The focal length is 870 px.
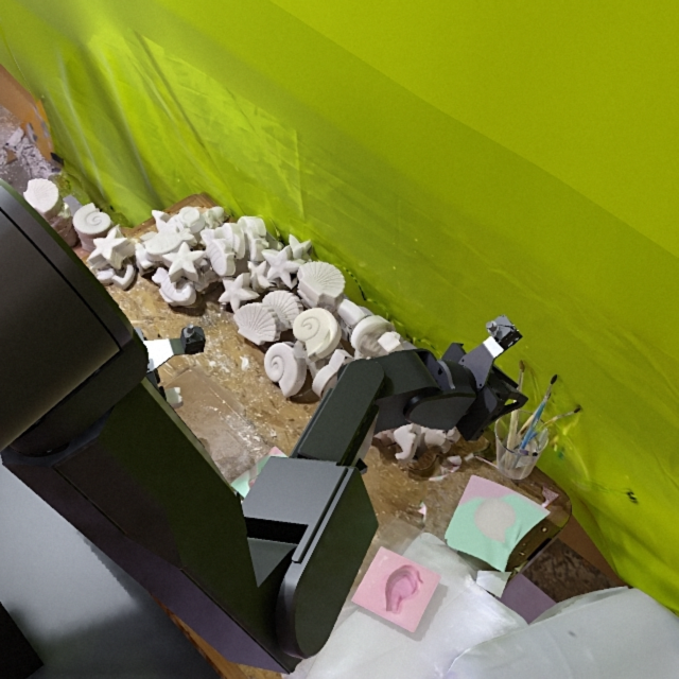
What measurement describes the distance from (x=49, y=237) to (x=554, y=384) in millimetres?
775

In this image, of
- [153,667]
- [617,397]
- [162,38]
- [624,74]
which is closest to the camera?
[624,74]

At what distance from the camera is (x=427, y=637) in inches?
40.99

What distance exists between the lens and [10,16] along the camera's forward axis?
5.636 ft

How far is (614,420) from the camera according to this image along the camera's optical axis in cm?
103.0

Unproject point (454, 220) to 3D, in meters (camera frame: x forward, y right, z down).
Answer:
(1.002, 0.132, -0.137)

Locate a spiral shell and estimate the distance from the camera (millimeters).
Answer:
(317,338), 1253 millimeters

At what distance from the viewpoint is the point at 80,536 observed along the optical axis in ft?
3.932

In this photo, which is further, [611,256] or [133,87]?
[133,87]

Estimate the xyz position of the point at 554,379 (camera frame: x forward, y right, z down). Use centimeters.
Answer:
(106.4, 26.2, 4.9)

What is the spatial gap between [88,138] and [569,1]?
1282 millimetres

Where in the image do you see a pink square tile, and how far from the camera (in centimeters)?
(407, 599), 105.8 centimeters

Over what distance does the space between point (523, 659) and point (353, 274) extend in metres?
0.588

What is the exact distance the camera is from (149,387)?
1.852ft

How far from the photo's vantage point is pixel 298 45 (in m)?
1.032

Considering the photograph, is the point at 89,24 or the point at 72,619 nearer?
the point at 72,619

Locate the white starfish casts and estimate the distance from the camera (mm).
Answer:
(289, 267), 1304 mm

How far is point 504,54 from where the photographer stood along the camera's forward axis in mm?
812

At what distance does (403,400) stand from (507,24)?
1.242ft

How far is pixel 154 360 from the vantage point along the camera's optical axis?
1.071 metres
